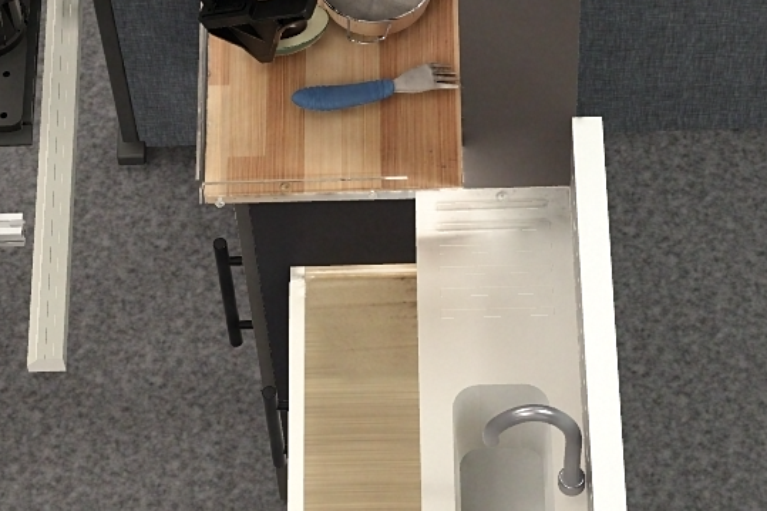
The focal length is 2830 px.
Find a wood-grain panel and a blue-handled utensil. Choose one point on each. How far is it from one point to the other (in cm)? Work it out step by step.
Wood-grain panel: pixel (298, 447), depth: about 224.6 cm
Blue-handled utensil: pixel (362, 94), depth: about 226.8 cm
Offset in the image plane: about 28.5 cm
Depth offset = 226.8 - 224.6 = 2.2 cm
Straight-line distance = sqrt(offset in the image plane^2 + depth offset^2) = sqrt(28.5^2 + 2.2^2) = 28.6 cm
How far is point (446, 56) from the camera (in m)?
2.29
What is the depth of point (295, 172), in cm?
224.5
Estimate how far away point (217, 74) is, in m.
2.30
